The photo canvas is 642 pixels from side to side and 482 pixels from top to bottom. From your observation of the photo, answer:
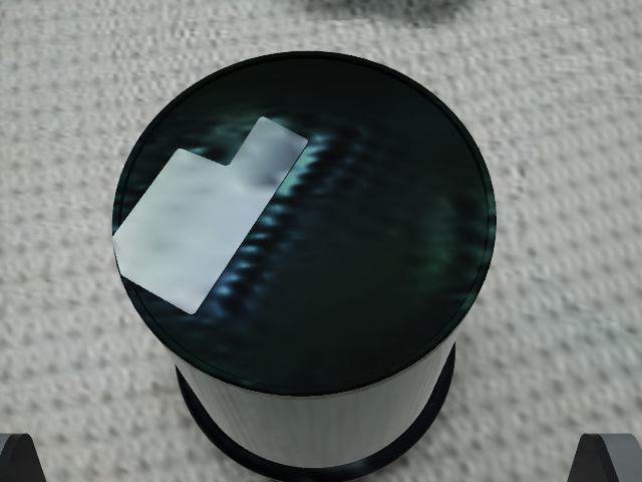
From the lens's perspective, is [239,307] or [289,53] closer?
[239,307]

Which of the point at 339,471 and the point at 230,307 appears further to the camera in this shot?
the point at 339,471

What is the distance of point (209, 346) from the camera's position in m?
0.15

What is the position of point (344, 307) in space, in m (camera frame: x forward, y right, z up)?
(0.153, 0.005, -0.013)

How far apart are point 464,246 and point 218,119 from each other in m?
0.06

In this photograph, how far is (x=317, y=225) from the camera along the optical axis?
0.526 feet

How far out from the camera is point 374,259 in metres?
0.16

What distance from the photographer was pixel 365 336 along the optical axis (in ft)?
0.49

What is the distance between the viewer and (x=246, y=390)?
147mm

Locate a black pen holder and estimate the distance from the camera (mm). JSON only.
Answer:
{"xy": [321, 354], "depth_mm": 149}

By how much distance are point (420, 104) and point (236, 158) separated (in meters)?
0.04

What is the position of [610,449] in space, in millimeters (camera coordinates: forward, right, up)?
(112, 42, -30)

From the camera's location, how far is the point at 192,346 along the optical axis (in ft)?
0.49

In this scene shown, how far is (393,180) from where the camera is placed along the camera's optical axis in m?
0.17

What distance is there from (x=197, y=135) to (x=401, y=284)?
57 mm

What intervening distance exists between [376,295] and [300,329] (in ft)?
0.06

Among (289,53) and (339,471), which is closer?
(289,53)

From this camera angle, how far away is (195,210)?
16.1cm
